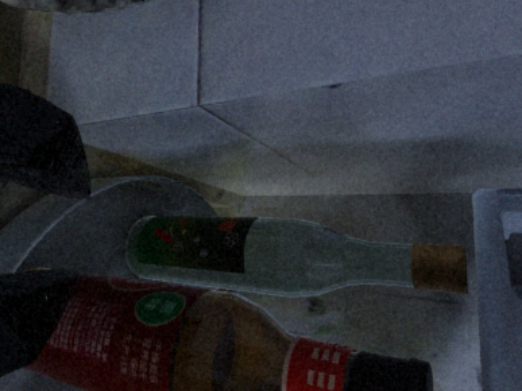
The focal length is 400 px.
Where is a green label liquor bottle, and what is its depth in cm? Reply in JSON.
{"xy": [289, 266], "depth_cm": 26.7}
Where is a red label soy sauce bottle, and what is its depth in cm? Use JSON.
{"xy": [193, 360], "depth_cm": 16.4}
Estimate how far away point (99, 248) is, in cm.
32.4
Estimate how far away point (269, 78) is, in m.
0.178
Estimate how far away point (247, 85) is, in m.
0.183
